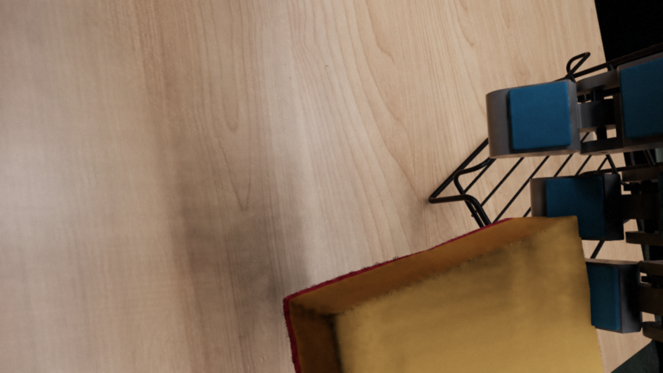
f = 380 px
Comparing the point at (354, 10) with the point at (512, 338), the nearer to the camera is the point at (512, 338).
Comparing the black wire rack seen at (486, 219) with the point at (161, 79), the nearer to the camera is the point at (161, 79).
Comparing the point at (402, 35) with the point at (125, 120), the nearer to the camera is the point at (125, 120).
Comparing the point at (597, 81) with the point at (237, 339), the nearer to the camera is the point at (597, 81).
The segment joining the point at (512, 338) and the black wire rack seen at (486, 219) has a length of 5.8 inches.
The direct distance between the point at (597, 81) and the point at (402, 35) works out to 7.5 inches.
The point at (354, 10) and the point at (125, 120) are 6.9 inches apart.
